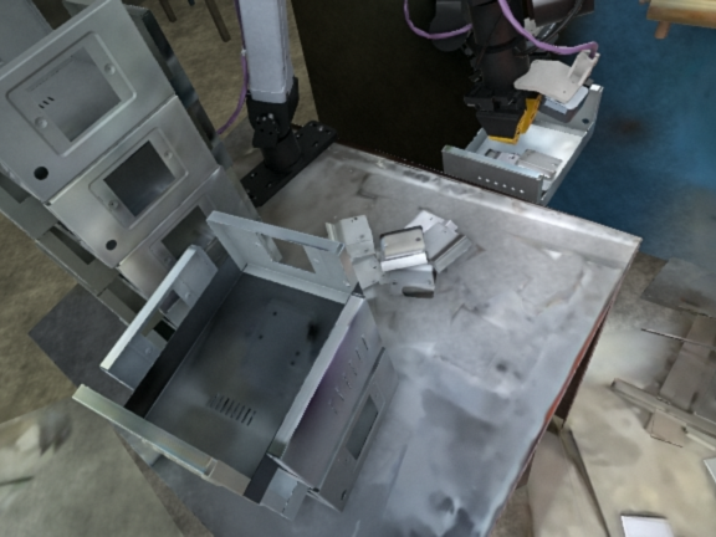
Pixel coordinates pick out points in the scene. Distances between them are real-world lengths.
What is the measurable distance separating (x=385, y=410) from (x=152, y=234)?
0.315 meters

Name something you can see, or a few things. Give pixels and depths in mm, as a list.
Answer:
- grey sheet steel casing [90,210]: 426 mm
- grey metal casing [252,342]: 497 mm
- silver component [445,243]: 664 mm

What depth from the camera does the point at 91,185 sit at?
0.420 m

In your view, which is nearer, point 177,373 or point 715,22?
point 177,373

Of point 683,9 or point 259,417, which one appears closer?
point 259,417

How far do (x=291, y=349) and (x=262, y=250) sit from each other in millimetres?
108

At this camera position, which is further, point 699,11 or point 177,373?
point 699,11

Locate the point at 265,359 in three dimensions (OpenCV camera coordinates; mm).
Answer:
(-92, 91, 483)

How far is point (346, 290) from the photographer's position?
502 mm

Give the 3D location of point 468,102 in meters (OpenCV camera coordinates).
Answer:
(0.140, -0.211, 0.639)

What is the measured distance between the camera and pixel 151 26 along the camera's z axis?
1.431ft

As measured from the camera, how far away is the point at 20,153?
0.366 metres

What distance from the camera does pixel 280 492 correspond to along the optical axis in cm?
49.7

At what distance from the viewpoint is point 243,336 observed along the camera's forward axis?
504 millimetres

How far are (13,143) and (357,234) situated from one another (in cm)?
43.9

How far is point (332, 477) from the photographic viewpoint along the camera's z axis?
1.499ft

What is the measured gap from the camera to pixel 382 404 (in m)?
0.542

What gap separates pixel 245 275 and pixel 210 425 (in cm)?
17.1
